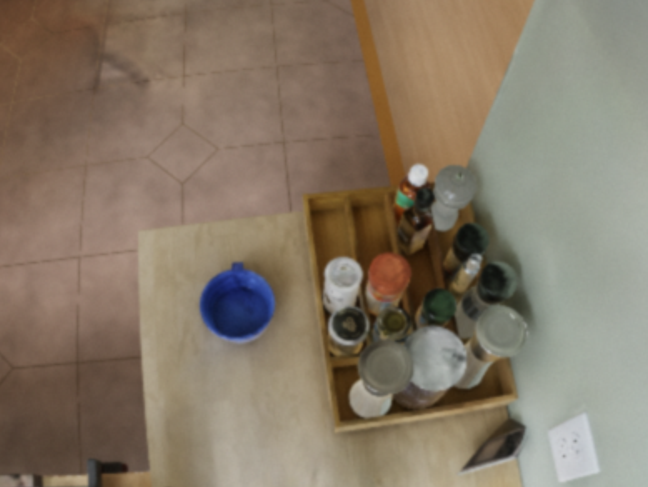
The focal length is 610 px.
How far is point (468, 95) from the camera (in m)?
2.27
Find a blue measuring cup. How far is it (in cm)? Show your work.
Pixel: (234, 311)
Endpoints: (211, 331), (264, 278)
Size in the image = sqrt((264 - 211)^2 + (331 - 278)^2) = 75 px
Physical size: about 11.1 cm
Depth = focal length * physical size / size in the image = 610 * 11.1 / 75 = 90.3 cm
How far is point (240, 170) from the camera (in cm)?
205.9
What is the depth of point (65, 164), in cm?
202.0
